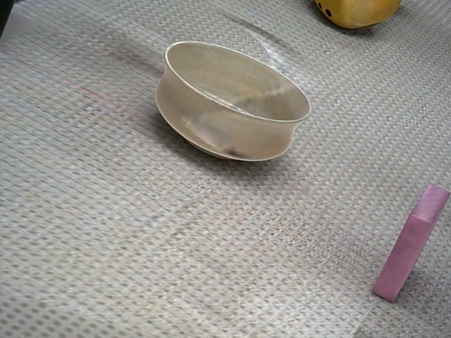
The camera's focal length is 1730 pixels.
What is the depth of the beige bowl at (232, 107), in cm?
128.2
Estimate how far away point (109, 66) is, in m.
1.374
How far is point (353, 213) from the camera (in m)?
1.305
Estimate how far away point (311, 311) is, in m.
1.142
